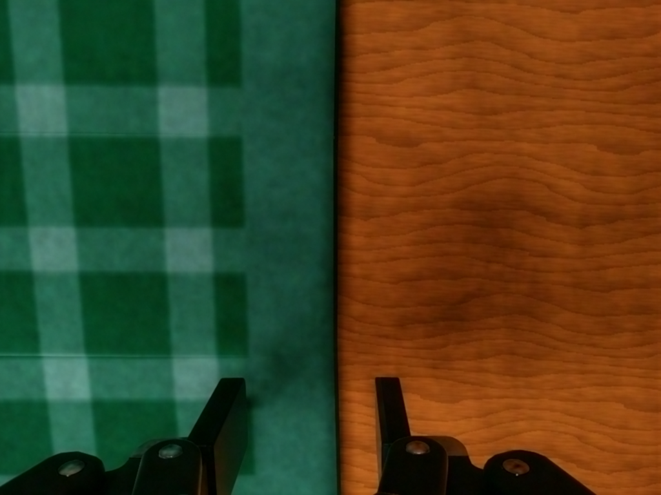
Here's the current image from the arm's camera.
In this image, the depth of pixel column 550, row 456 is roughly 17.8 centimeters.
Of the two, pixel column 309, row 19 and pixel column 56, row 468, the one nearest the camera is pixel column 56, row 468.
The distance between the lens and pixel column 241, row 24 is 15.3 centimeters.
In camera coordinates, pixel column 448, row 165 has a depth of 16.2 centimeters.
The distance from the camera to pixel column 629, row 310 is 16.9 centimeters.
In camera coordinates, pixel column 346, row 266 has a depth of 16.9 centimeters.
